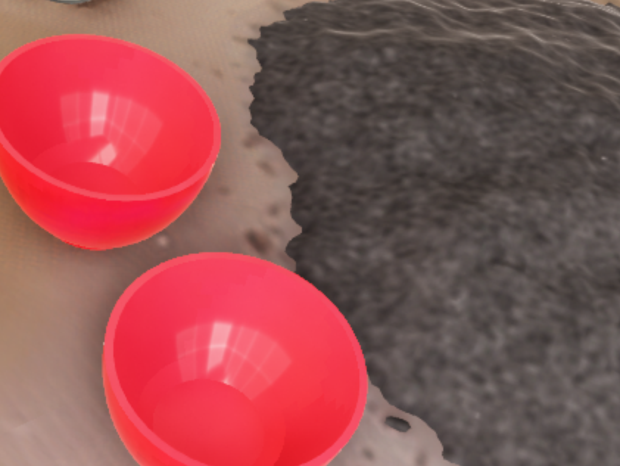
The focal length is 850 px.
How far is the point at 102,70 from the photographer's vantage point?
0.172m

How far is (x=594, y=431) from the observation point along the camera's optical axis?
166 millimetres

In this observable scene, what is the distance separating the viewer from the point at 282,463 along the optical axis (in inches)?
5.52

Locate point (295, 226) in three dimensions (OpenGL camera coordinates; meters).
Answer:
(-0.003, 0.001, -0.189)

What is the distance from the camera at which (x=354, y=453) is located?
155 millimetres

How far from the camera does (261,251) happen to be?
0.181 metres

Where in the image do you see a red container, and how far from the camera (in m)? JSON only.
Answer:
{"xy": [227, 354], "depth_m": 0.152}

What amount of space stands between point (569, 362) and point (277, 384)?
6.1 cm

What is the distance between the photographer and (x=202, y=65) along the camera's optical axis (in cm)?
21.5

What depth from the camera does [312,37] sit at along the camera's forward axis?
22.6 cm

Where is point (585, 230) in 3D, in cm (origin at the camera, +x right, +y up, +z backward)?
(5.9, 0.0, -18.8)

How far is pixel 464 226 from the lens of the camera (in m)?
0.183
